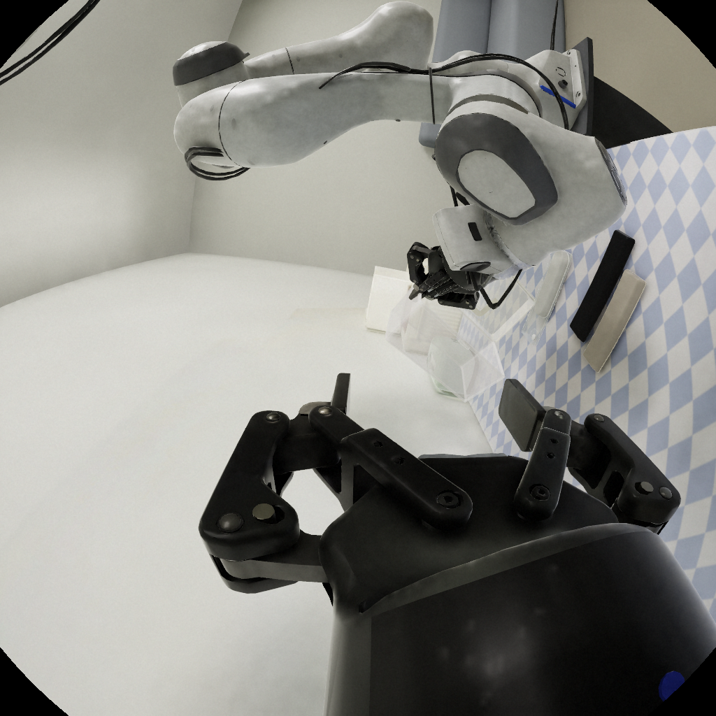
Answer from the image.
Prompt: How do pixel column 282, row 540 and the black remote @ column 610, row 274 compare, which is closer to the camera? Answer in a sentence.
Response: Comparing pixel column 282, row 540 with the black remote @ column 610, row 274, the nearer to the camera is pixel column 282, row 540.

Prompt: The black remote @ column 610, row 274 and the cream remote @ column 600, row 344: distance? Answer in a sentence.
Response: The Euclidean distance from the black remote @ column 610, row 274 to the cream remote @ column 600, row 344 measures 9.5 centimeters.

Prompt: Compare the depth of pixel column 340, row 648 and the cream remote @ column 600, row 344. Which is farther? Answer in a sentence.
Response: Comparing the cream remote @ column 600, row 344 and pixel column 340, row 648, the more distant object is the cream remote @ column 600, row 344.

Prompt: Find the distance between pixel column 555, row 203 and the camera. Tell me briefly.
Response: Pixel column 555, row 203 sits 20.7 centimeters from the camera.

